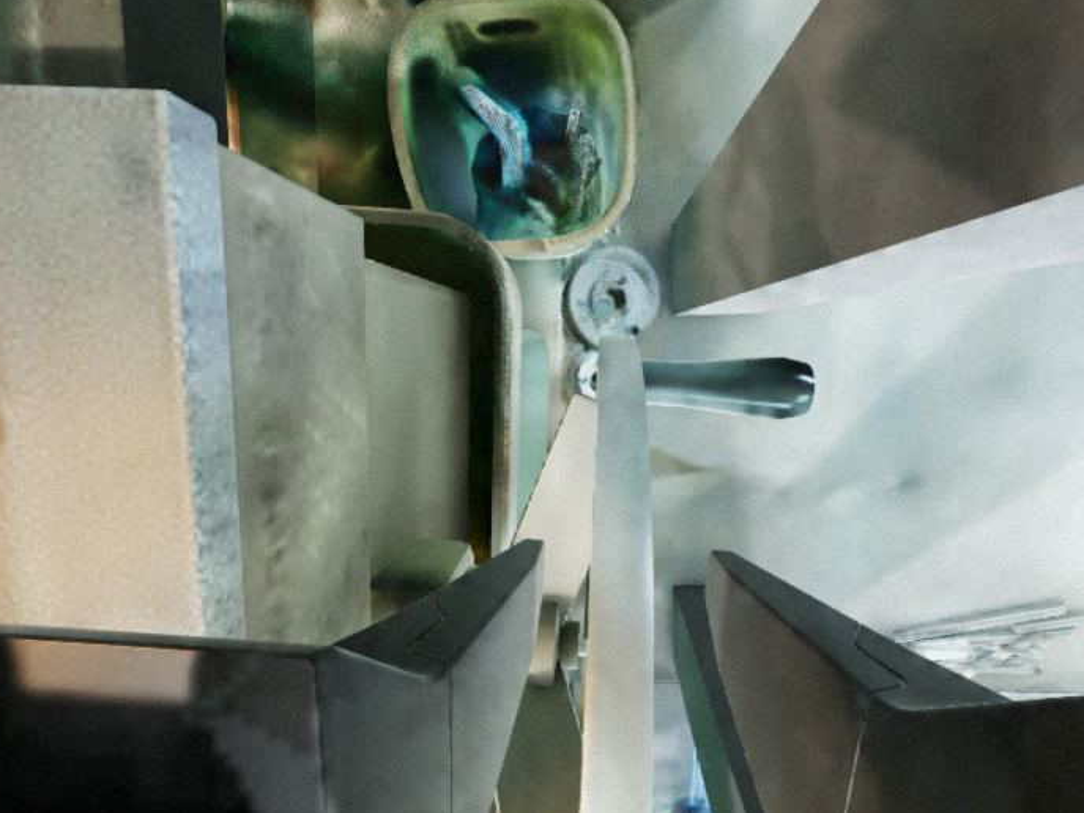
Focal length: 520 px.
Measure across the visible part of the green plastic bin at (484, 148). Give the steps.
Physical span ≈ 26.2 cm
Edges: (390, 122), (636, 122)
Span in pixels = 636 - 390 = 246 px
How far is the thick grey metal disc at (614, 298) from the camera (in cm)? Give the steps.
Physical span ≈ 12.9 cm
Edges: (562, 315), (646, 289)
Span in pixels = √((646 - 562)² + (315 - 289)²) = 88 px
Distance = focal length · physical span / span in pixels = 520 · 12.9 / 88 = 76.2 cm
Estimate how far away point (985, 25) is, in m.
0.161
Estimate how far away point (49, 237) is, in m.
0.092
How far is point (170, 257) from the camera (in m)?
0.092
